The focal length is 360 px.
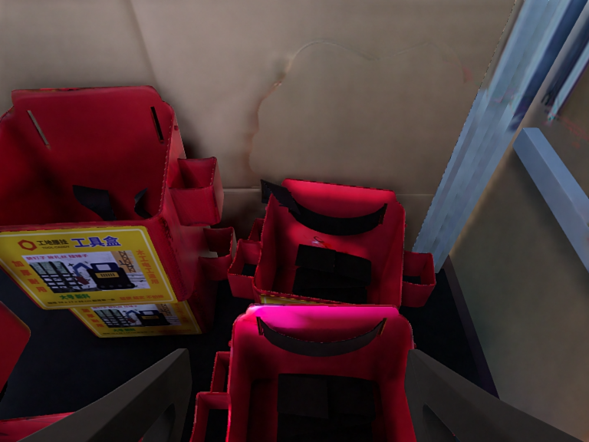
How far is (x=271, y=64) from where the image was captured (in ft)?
0.999

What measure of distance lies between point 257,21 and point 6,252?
0.269m

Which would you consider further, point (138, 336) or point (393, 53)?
point (138, 336)

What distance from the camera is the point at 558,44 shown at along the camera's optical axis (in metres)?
0.271

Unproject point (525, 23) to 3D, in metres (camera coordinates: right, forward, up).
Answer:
(0.171, 0.263, 0.146)

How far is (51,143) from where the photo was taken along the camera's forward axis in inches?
13.36

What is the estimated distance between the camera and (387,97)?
0.323 m

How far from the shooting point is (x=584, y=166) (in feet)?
0.929

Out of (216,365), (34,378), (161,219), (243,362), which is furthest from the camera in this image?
(34,378)

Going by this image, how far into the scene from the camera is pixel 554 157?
1.003 ft

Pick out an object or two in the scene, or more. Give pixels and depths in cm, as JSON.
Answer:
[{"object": "red tool caddy", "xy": [116, 262], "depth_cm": 29.7}]

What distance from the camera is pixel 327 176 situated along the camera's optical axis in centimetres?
39.7

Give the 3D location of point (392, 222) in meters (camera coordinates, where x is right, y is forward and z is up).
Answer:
(0.113, 0.412, -0.002)

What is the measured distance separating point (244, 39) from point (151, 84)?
9.8cm

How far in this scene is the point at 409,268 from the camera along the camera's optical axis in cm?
40.9

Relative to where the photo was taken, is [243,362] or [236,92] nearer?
[236,92]

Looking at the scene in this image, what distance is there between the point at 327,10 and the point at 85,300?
328 mm

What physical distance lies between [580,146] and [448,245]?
199mm
